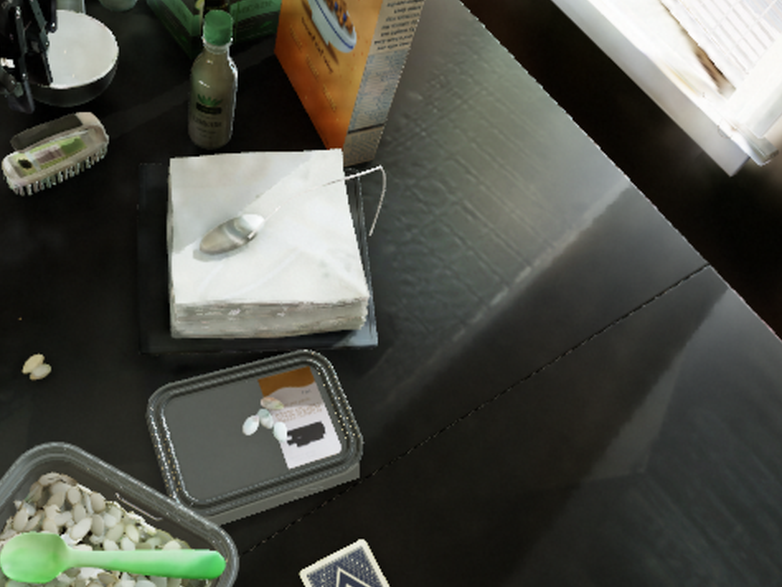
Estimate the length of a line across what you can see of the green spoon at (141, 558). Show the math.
Physical size ~ 15.8 cm
Opposite edges: (0, 558), (224, 558)
Apparent size = 224 - 0 = 224 px
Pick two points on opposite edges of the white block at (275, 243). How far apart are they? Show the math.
Physical size ~ 17.0 cm
Opposite edges: (168, 248), (356, 241)
Apparent size = sqrt((356 - 168)**2 + (248 - 241)**2) = 188 px
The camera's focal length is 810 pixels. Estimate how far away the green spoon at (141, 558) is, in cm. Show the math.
Depth = focal length * physical size / apparent size = 810 * 15.8 / 224 = 57.1 cm
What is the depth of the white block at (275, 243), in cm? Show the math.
Depth = focal length * physical size / apparent size = 810 * 17.0 / 188 = 73.2 cm
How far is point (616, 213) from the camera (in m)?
0.98
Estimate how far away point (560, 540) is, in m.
0.74
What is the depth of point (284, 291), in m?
0.71
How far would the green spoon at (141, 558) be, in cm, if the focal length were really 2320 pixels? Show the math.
Depth = focal length * physical size / apparent size = 2320 * 15.8 / 224 = 163.6 cm
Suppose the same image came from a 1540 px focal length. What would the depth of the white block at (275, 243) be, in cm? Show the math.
Depth = focal length * physical size / apparent size = 1540 * 17.0 / 188 = 139.3 cm
